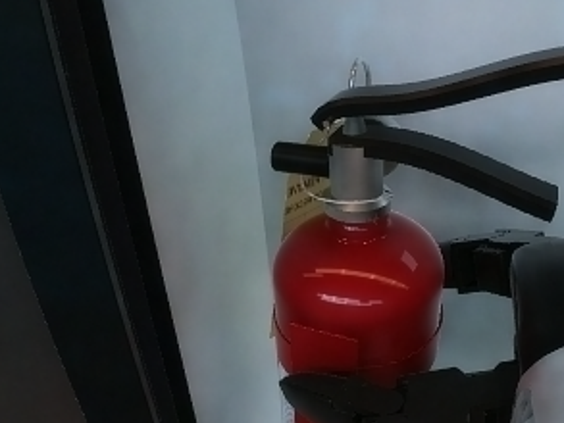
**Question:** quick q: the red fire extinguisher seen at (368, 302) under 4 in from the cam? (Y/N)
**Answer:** N.

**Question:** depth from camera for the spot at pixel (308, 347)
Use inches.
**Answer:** 8.7 in.

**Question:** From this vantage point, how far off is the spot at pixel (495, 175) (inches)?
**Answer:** 7.4 in.

